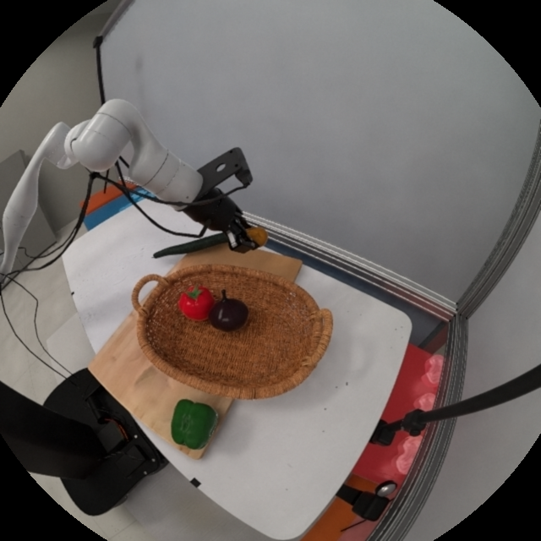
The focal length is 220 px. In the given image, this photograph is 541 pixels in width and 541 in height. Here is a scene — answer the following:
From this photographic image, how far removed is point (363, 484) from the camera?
492 mm

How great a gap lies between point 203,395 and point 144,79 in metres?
1.617

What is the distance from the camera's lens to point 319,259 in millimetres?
813

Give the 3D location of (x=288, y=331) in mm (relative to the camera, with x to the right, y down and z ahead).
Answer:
(40, 134, 461)

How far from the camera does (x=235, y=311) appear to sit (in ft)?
1.378

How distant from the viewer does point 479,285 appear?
0.439 meters

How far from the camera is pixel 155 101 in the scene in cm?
87.9

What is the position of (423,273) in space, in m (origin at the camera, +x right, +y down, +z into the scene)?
(0.523, 0.010, 0.614)

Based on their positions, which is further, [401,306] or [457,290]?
[401,306]

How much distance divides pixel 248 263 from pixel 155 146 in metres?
0.436

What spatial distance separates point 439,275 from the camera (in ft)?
1.894

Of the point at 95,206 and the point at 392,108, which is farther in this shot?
the point at 95,206

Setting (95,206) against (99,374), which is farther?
(95,206)

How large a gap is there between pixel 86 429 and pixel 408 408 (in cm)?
103.6

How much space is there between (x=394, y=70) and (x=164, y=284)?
79.2 cm

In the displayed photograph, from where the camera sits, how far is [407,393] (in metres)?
0.462

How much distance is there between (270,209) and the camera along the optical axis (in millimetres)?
892
